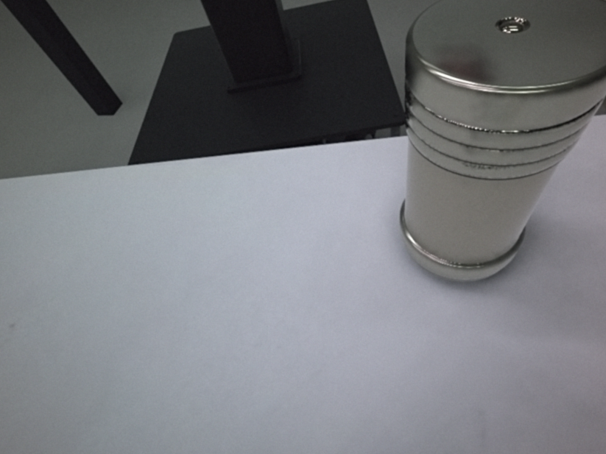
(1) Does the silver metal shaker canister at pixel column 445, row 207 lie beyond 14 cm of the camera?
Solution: no
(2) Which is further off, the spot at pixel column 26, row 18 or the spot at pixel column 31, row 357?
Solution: the spot at pixel column 26, row 18
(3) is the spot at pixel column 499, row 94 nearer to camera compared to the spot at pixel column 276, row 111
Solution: yes
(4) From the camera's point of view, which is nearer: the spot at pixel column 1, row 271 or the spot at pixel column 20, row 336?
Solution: the spot at pixel column 20, row 336
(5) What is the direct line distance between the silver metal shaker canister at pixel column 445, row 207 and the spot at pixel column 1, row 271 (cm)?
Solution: 19.6 cm
